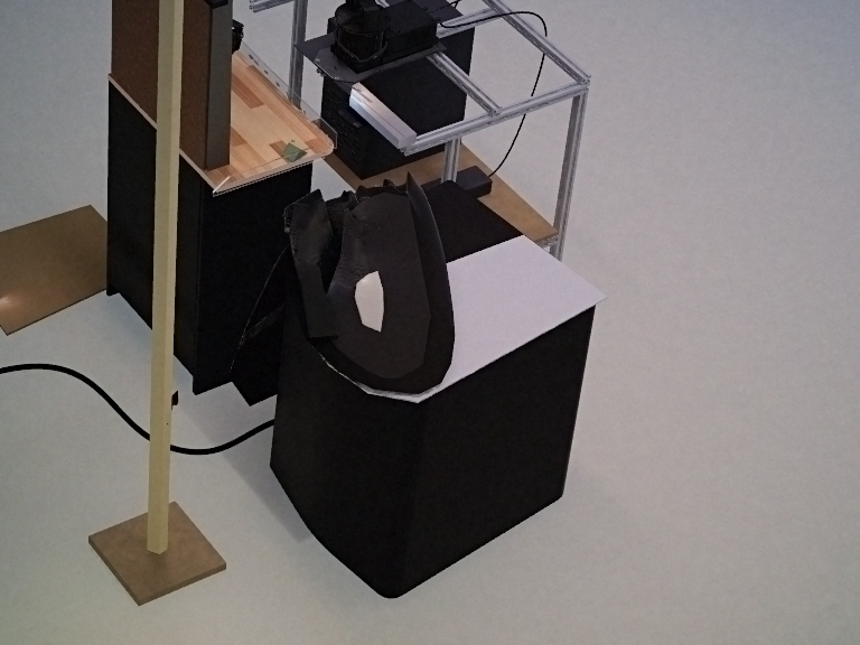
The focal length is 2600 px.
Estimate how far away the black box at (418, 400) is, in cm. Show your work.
Real span ≈ 68.3 cm
Edge pixels: (288, 497), (583, 278)
Span in pixels = √((583 - 288)² + (497 - 278)²) = 367 px
Depth = focal length · real span / span in pixels = 2600 · 68.3 / 367 = 483.9 cm
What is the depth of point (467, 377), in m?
4.36
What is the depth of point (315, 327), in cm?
434.6
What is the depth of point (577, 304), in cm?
450.4
